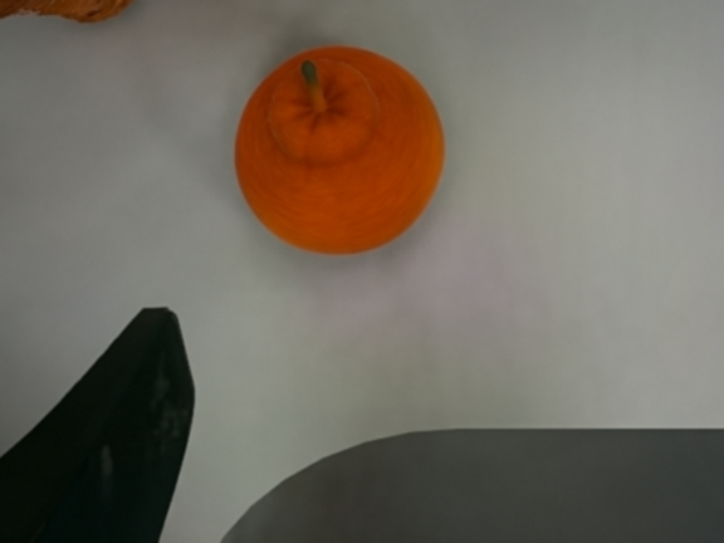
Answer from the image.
For a two-finger grasp, how wide is the orange? -> 84 mm.
Find the depth of the orange. -> 335 mm.
